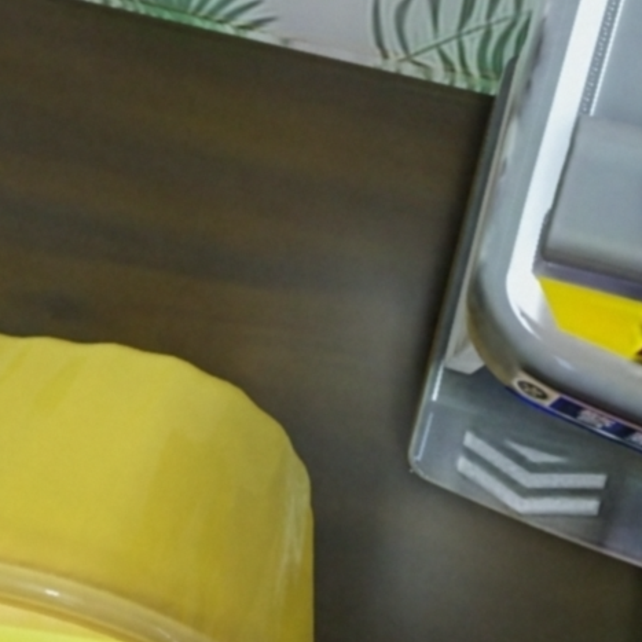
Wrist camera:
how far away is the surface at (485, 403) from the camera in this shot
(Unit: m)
approx. 0.235 metres
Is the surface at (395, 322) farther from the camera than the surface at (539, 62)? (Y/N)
Y
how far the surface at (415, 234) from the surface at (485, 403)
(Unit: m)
approx. 0.079 metres
